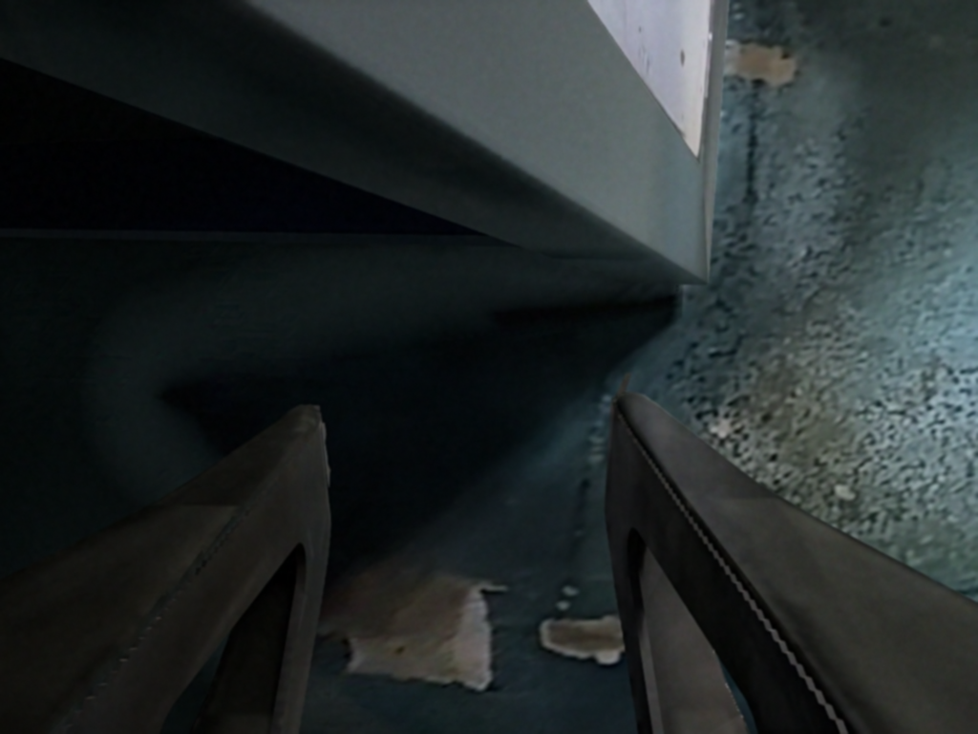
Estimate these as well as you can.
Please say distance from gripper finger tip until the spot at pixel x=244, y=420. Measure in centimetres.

About 26.1 centimetres.

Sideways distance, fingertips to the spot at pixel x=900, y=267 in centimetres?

Should be 12.8 centimetres right.

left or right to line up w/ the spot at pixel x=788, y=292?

My answer: right.

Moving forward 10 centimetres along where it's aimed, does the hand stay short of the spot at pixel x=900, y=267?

Yes

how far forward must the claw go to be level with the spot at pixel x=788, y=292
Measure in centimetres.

Looks like 15.4 centimetres.

